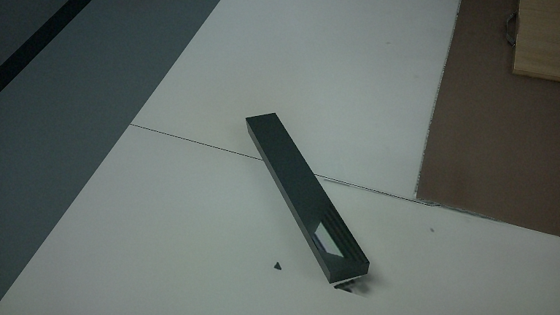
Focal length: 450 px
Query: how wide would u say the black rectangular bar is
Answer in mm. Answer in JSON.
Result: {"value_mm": 57}
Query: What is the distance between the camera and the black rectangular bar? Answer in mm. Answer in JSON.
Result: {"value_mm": 689}
